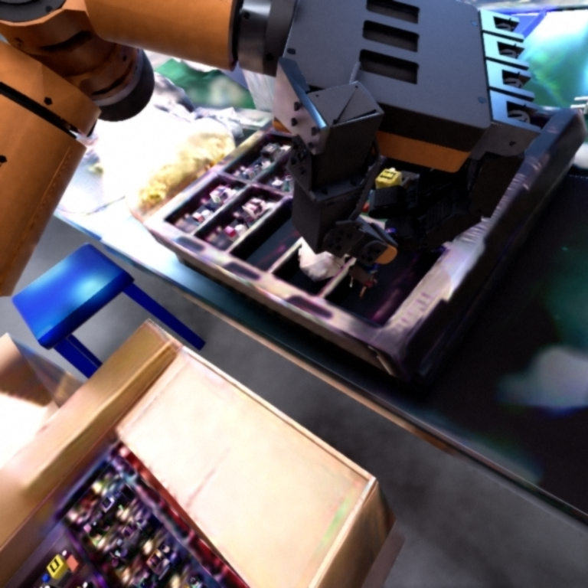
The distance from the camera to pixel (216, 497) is 0.564 m.
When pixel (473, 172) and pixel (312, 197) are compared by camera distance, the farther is pixel (473, 172).
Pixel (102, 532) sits 0.609 m from the camera.
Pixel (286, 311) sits 0.375 m from the camera.
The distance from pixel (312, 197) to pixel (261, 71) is 0.103 m.
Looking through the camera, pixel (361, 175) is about 0.219 m away.
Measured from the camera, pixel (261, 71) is 0.243 m away.
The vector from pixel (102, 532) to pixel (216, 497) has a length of 0.211 m.
